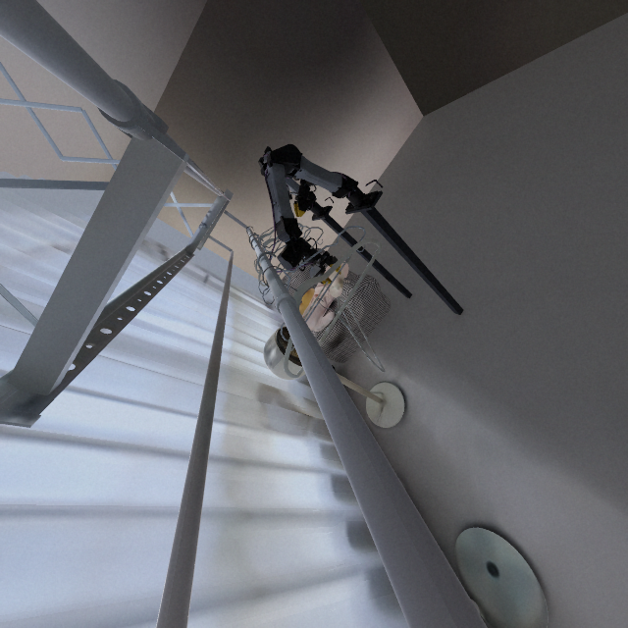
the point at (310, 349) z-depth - 190 millimeters.
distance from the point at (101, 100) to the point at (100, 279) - 193 millimeters.
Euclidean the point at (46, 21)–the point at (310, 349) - 226 millimeters.
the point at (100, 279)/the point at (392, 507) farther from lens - The point at (100, 279).
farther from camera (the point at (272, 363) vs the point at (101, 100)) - The point at (272, 363).
